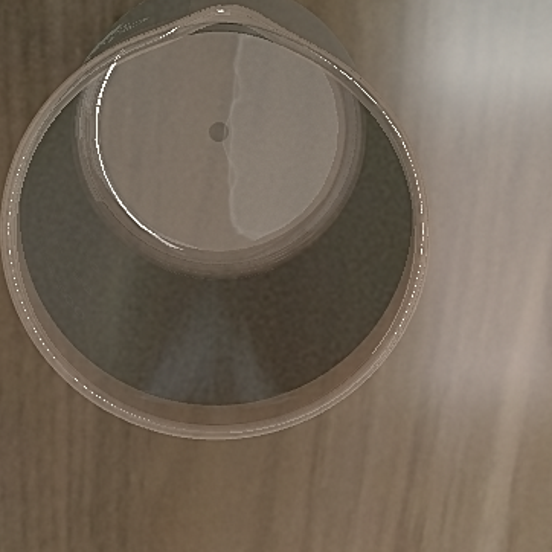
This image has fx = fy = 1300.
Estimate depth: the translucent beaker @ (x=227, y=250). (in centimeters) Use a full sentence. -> From the lens, the translucent beaker @ (x=227, y=250) is about 31.6 centimeters away.
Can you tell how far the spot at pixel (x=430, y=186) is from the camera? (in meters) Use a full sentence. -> Seen from the camera, the spot at pixel (x=430, y=186) lies at a depth of 0.315 meters.
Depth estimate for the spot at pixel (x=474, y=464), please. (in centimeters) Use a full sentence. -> From where the picture was taken, the spot at pixel (x=474, y=464) is about 33.7 centimeters away.
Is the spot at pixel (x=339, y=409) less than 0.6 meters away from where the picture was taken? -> Yes.
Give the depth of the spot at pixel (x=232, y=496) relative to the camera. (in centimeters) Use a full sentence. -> The spot at pixel (x=232, y=496) has a depth from the camera of 33.8 centimeters.
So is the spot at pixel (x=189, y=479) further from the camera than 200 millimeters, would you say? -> Yes.
